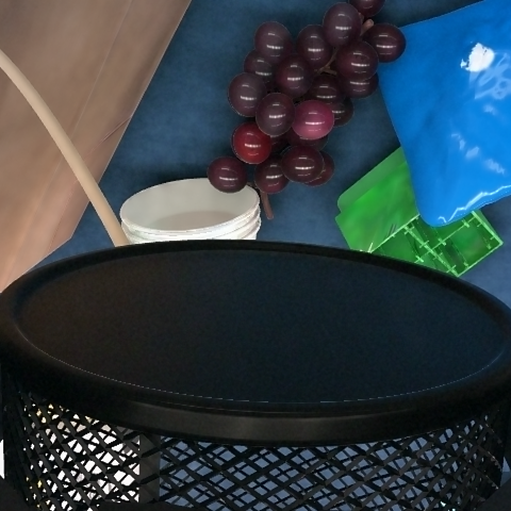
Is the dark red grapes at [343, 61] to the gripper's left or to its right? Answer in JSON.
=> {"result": "right"}
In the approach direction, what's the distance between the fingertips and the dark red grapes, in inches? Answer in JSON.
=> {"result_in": 11.9}
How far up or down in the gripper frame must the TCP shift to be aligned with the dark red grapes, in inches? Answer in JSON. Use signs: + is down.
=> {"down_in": -1.1}
